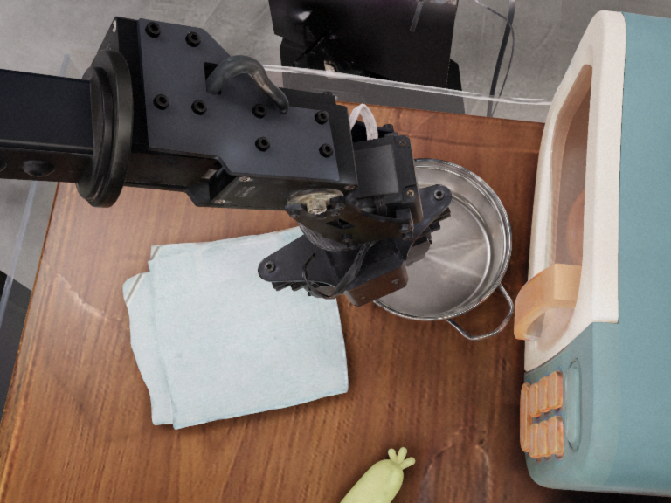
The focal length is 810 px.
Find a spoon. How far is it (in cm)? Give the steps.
Position in the image: (373, 485)
Endpoints: (367, 470), (395, 495)
Apparent size = √((395 − 367)² + (495 − 470)²) = 38 px
True size ≈ 2.1 cm
Depth = focal length × true size ÷ apparent size = 810 × 2.1 ÷ 38 = 44.8 cm
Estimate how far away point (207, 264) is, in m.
0.493
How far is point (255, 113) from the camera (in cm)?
26.7
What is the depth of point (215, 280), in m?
0.490
